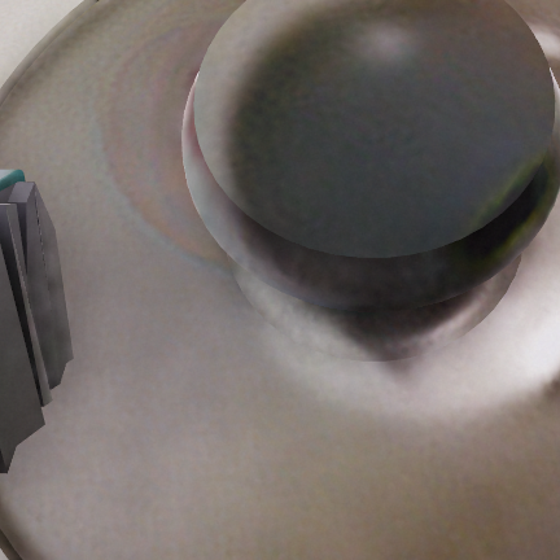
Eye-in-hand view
Question: Determine how far the end effector tips are from pixel (368,83). (in centimetres) Just the number.
Answer: 2.5

